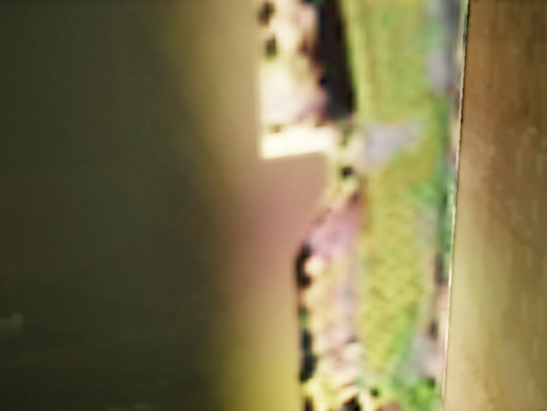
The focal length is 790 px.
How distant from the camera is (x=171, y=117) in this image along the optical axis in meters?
0.451

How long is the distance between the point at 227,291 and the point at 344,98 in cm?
14.5

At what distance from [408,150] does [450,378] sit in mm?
183

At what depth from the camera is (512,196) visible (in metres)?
0.446

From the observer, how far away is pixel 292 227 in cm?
50.3

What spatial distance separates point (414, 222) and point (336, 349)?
10.7 cm

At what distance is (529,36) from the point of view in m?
0.403

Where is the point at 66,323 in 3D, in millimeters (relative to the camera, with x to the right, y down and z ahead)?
(-129, 74, 491)

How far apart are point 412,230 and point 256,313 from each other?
0.118 metres

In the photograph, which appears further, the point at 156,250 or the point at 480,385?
the point at 480,385

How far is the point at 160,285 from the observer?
1.629ft

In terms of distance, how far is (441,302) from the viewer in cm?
56.0

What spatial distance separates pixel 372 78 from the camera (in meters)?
0.472

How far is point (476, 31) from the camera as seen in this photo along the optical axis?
1.498 ft

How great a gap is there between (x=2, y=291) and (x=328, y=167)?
21.1 cm

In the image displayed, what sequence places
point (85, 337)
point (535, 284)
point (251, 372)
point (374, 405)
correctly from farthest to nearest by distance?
point (374, 405), point (251, 372), point (85, 337), point (535, 284)

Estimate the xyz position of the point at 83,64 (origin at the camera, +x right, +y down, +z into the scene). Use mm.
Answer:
(-103, -76, 425)

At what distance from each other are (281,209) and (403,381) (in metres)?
0.180

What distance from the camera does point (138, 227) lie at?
475 mm

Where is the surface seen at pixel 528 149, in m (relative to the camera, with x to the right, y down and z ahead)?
(0.136, -0.030, 0.421)

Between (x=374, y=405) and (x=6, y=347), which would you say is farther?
(x=374, y=405)

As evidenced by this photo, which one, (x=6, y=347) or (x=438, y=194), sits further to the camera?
(x=438, y=194)

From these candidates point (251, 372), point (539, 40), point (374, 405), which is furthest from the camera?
point (374, 405)
